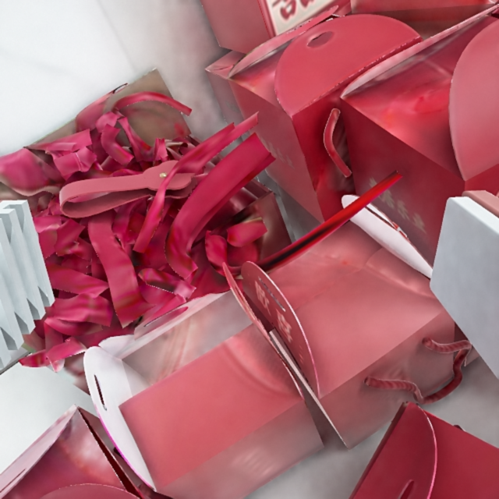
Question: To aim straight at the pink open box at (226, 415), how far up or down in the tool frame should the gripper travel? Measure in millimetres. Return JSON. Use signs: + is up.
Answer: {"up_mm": -139}

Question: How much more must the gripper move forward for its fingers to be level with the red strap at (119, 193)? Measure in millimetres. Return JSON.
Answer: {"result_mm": 210}

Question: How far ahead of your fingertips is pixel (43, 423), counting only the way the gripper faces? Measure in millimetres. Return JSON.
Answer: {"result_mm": 190}

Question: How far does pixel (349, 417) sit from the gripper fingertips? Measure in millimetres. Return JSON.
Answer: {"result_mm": 204}

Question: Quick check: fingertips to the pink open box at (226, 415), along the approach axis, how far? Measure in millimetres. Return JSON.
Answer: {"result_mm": 85}

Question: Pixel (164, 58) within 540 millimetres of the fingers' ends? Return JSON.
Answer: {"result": true}

